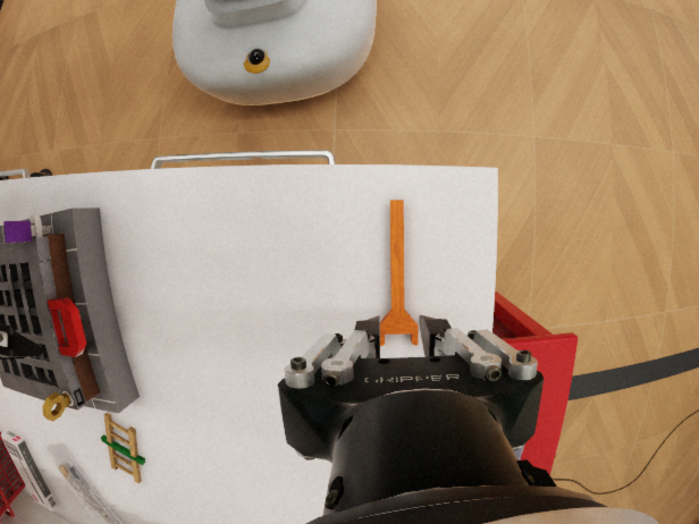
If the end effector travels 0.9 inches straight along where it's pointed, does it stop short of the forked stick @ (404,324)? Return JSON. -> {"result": true}
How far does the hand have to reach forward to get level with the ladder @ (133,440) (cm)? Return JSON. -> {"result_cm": 4.2}
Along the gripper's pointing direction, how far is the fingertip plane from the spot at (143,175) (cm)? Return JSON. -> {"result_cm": 4.9}
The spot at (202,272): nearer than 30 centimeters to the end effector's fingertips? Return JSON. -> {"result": true}
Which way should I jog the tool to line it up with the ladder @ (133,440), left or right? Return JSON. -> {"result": "left"}
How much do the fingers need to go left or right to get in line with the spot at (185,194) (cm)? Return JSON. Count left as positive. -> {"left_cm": 17.8}
